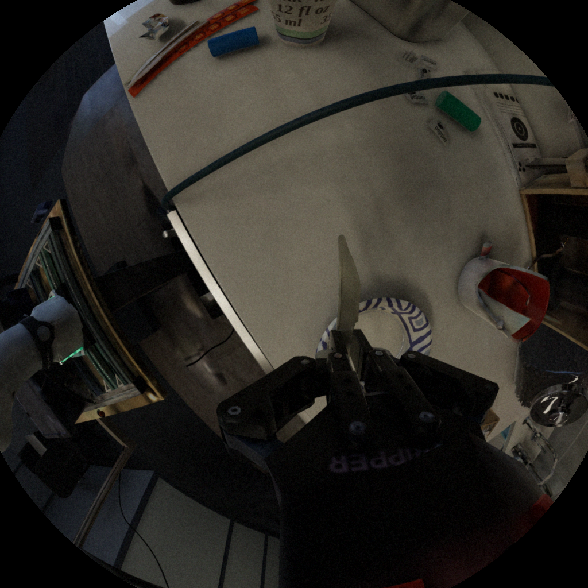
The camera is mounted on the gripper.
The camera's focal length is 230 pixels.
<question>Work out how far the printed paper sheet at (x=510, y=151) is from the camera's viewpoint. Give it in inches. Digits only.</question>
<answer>7.5</answer>
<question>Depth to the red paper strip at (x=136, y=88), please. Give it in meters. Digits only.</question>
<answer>0.176</answer>
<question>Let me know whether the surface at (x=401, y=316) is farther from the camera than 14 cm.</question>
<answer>Yes.</answer>
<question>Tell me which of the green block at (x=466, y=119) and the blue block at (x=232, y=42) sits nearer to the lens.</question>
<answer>blue block</answer>
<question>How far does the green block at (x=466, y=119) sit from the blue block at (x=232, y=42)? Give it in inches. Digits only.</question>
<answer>12.0</answer>
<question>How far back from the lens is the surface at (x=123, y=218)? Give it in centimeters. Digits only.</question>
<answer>104.9</answer>
